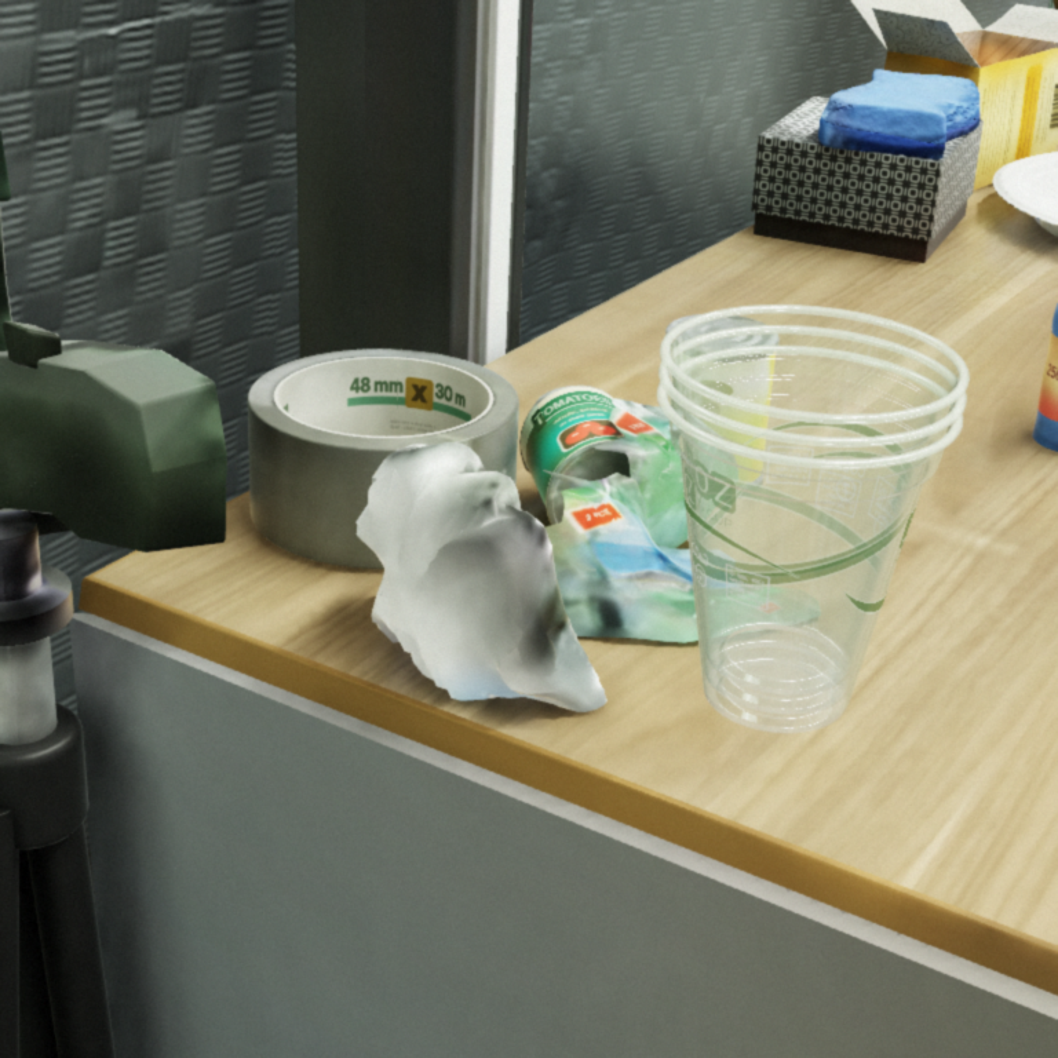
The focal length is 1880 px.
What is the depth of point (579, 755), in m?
0.602
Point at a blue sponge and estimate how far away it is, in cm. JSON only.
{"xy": [951, 112], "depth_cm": 107.0}
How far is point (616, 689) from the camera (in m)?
0.639
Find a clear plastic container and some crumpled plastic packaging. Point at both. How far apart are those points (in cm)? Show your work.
Clear plastic container: pixel (842, 371), depth ≈ 62.3 cm
Crumpled plastic packaging: pixel (442, 558), depth ≈ 59.1 cm
Offset in the image plane ≈ 14.5 cm
Depth offset = 62.3 − 59.1 = 3.2 cm
Distance = √(offset in the image plane² + depth offset²) = √(14.5² + 3.2²) = 14.8 cm
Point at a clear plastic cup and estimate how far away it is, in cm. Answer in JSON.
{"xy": [711, 422], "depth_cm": 55.7}
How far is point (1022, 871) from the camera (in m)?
0.556
